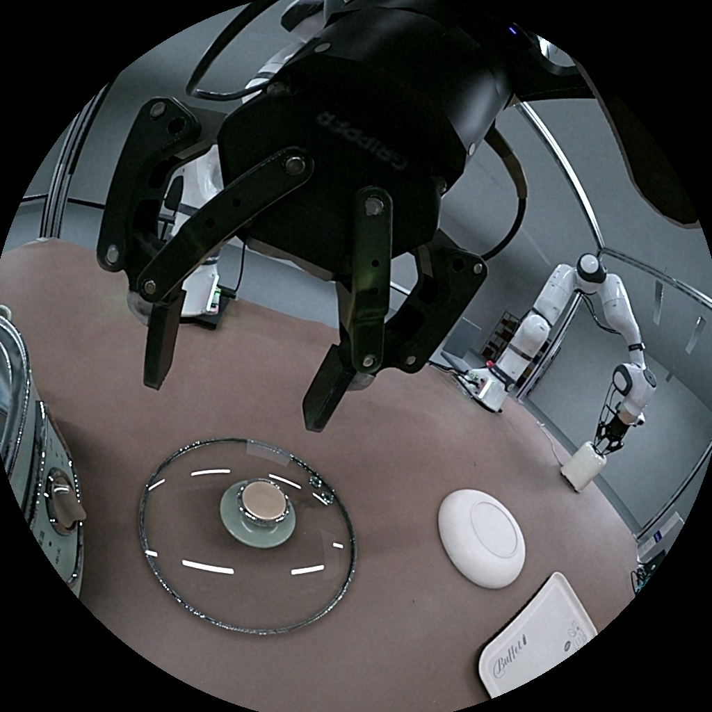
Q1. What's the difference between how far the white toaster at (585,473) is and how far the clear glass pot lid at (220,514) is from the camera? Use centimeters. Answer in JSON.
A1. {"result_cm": 40.4}

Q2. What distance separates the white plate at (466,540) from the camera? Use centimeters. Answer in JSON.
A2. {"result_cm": 25.8}

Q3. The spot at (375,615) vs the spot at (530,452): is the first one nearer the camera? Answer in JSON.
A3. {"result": true}

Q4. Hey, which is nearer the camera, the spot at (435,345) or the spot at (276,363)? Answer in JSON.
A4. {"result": "spot at (435,345)"}

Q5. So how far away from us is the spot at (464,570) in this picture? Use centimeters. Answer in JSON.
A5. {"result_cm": 22.9}

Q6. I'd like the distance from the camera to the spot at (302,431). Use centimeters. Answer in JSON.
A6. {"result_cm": 35.6}

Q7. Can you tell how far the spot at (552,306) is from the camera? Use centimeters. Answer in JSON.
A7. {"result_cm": 71.0}

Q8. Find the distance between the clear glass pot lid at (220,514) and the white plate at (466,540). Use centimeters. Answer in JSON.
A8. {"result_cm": 30.4}

